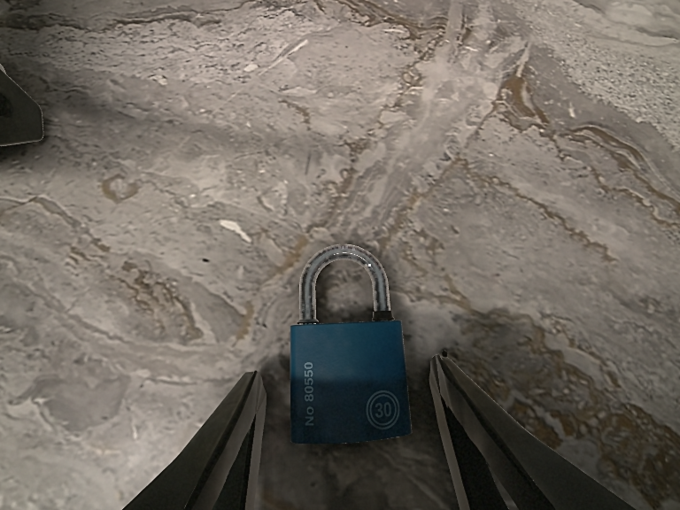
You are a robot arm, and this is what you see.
Question: Determine the axial distance between the fingertips and pixel (x=321, y=216). No need to be exact.
Answer: 2 inches.

Question: Estimate the left/right move needed to align the gripper with pixel (x=111, y=334). No need to be exact.
Answer: Left by 3 inches.

Question: How far are the tips of the gripper jaws from pixel (x=40, y=192)? No need to be exact.
Answer: 6 inches.

Question: Let me know the depth of pixel (x=111, y=334). No need to be exact.
Answer: 4 inches.

